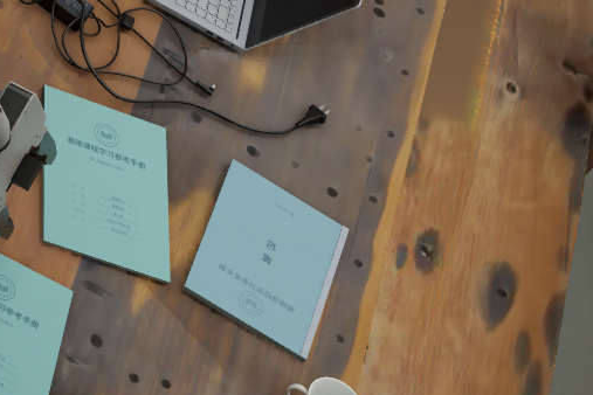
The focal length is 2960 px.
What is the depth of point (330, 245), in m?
4.501
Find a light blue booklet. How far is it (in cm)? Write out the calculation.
Position in the image: (269, 260)
Endpoints: (207, 223), (327, 296)
Size in pixels = sqrt((327 - 207)**2 + (296 - 223)**2) = 140 px
Actual size ~ 21.3 cm
Depth = focal length * actual size / size in pixels = 2960 * 21.3 / 140 = 450.3 cm
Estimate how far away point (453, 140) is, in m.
5.335
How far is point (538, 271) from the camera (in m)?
5.258
